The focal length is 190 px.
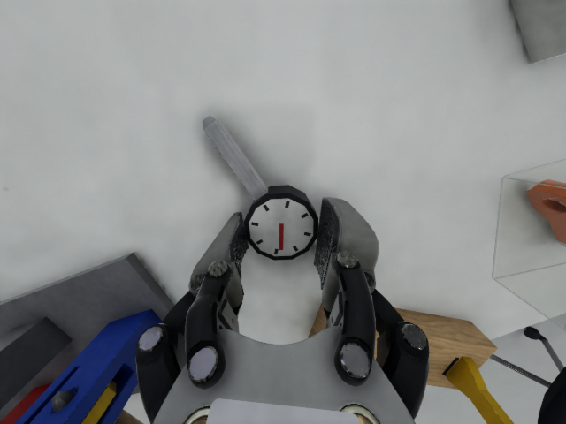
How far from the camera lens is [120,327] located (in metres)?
0.147

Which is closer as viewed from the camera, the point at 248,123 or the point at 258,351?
the point at 258,351

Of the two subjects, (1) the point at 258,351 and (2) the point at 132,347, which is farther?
(2) the point at 132,347

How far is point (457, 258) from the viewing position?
148 mm

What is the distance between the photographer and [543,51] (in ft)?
0.311

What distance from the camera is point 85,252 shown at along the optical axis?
5.78 inches

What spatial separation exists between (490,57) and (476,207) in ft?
0.287

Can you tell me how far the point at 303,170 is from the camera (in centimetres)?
12.4

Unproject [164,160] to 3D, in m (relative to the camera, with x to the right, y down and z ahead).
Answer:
(-0.075, -0.033, 0.122)

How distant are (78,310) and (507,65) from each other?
331 mm

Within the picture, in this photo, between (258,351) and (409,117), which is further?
(409,117)

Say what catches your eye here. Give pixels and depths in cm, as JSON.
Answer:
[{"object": "gauge", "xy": [281, 230], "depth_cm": 11.5}, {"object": "yellow bar", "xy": [473, 384], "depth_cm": 14.2}]

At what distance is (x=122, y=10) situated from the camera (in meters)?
0.095

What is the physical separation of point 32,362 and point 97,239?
104 mm

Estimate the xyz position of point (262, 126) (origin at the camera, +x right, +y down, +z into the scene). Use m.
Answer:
(-0.012, -0.051, 0.114)

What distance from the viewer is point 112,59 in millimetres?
103

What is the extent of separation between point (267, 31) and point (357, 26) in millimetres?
46

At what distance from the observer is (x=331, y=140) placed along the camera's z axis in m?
0.117
